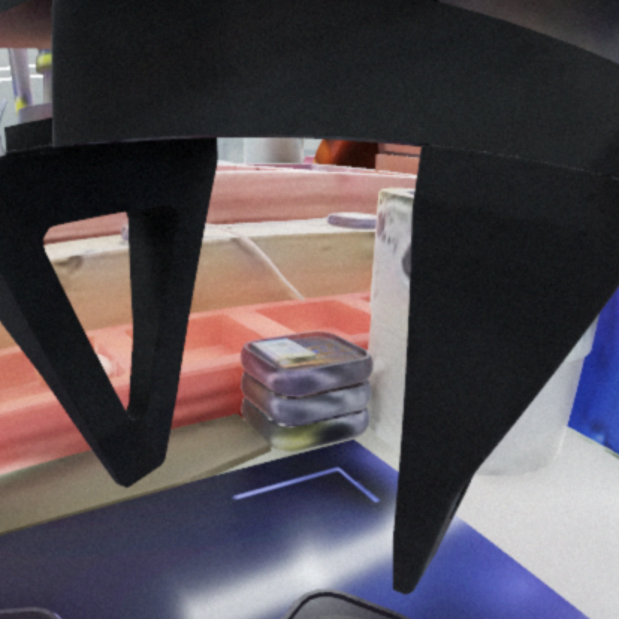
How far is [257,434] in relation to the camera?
23.0 cm

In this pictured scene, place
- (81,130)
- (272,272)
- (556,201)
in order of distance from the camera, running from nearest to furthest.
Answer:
(556,201) → (81,130) → (272,272)

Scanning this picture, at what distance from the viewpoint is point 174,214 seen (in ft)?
0.416

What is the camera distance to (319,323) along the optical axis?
13.89 inches

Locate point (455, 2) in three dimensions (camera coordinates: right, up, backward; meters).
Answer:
(0.019, 0.043, -0.072)

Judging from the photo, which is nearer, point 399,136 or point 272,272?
point 399,136

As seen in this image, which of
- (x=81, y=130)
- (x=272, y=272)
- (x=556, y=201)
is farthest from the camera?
(x=272, y=272)

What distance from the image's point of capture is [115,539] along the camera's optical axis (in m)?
0.162

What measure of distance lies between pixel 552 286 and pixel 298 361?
182 millimetres

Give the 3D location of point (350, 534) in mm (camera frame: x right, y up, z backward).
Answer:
(13, -69, -171)

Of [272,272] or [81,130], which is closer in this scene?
[81,130]

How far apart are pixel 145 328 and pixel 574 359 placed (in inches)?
6.34

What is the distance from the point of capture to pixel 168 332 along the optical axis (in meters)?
0.128

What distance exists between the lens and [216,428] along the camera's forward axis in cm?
23.4

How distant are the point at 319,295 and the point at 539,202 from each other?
0.320 meters

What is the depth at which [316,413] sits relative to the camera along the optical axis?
0.220 metres

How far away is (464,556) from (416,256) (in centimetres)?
13.9

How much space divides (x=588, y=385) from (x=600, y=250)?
0.770ft

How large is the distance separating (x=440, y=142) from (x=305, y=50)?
18 mm

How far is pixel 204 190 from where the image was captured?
0.133 m

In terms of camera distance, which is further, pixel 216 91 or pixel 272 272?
pixel 272 272

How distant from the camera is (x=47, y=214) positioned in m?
0.095

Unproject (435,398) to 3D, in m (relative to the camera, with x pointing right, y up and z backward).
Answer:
(0.014, -0.010, -0.063)
